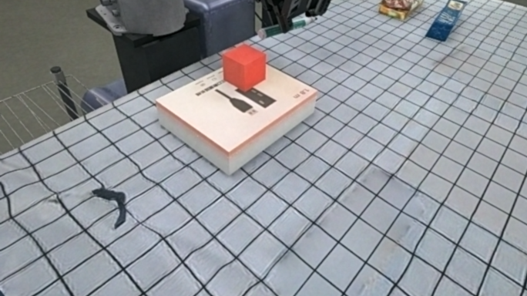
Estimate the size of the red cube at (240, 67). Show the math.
Real size ≈ 6.9 cm
Opposite edges: (222, 67), (265, 67)
Apparent size = 265 - 222 = 43 px
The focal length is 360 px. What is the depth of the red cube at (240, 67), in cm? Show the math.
Distance from the camera = focal length * real size / apparent size = 360 * 6.9 / 43 = 57.8 cm
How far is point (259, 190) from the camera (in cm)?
47.9
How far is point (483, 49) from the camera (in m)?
0.86
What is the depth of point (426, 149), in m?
0.57
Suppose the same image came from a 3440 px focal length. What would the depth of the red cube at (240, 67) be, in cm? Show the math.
Distance from the camera = focal length * real size / apparent size = 3440 * 6.9 / 43 = 552.0 cm
